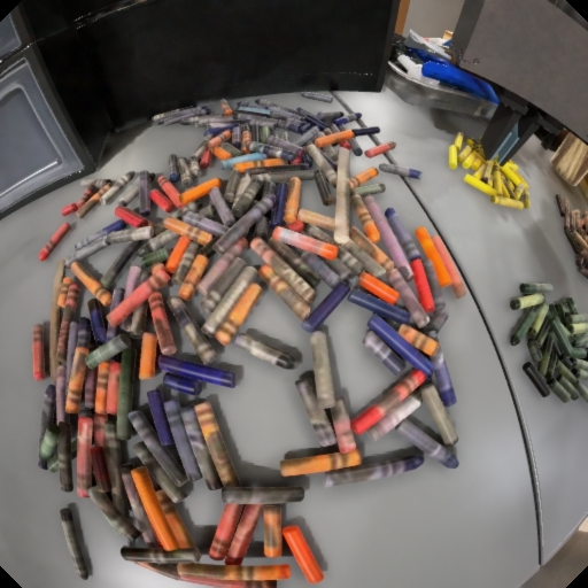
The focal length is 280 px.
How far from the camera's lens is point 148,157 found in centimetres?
21.2

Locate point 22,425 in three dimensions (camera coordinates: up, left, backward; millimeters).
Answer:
(-88, 182, -105)

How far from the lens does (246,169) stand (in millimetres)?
191

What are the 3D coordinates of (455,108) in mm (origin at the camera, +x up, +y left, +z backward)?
(270, -235, -289)

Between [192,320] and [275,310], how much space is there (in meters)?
0.04

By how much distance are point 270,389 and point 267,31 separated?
0.33 m

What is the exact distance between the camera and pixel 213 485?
0.10 meters

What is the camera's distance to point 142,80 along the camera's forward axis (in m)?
0.20

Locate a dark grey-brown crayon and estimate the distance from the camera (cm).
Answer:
(139,556), 7.4 cm

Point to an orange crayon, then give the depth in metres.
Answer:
(410, 337), 0.138 metres

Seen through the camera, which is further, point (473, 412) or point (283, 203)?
point (283, 203)

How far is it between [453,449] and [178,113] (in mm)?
374

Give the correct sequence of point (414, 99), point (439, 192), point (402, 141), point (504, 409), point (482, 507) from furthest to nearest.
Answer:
point (414, 99) → point (402, 141) → point (439, 192) → point (504, 409) → point (482, 507)

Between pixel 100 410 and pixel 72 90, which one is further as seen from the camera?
pixel 72 90

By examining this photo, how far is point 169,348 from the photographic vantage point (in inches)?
5.14

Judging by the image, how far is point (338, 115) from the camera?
23.8 centimetres

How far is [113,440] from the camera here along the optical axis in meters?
0.11

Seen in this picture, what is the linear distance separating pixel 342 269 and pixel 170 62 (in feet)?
0.91

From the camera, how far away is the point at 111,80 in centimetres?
18.3
